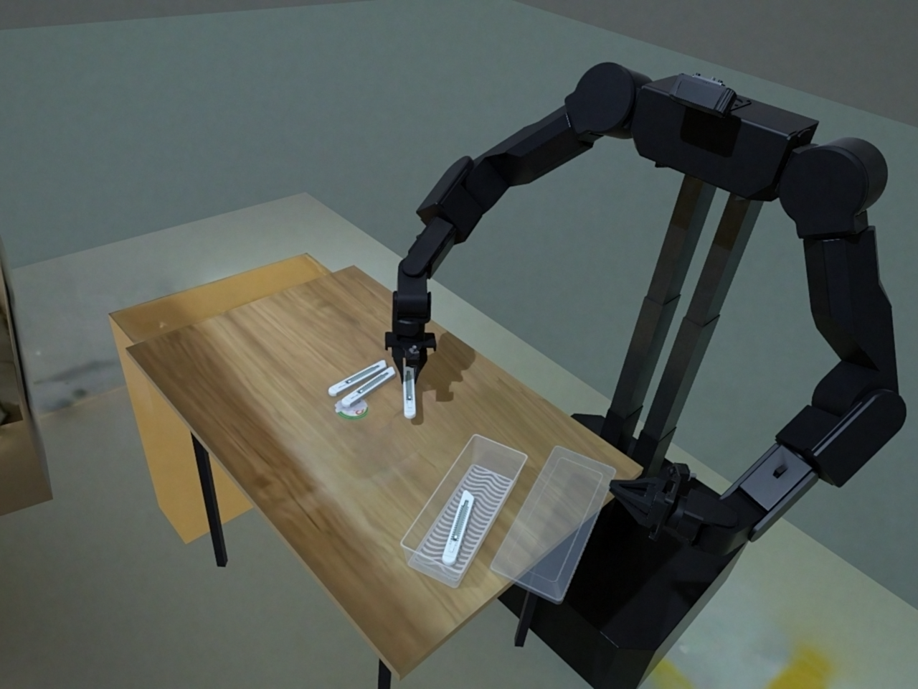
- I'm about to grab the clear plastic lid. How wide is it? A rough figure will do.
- 11 centimetres
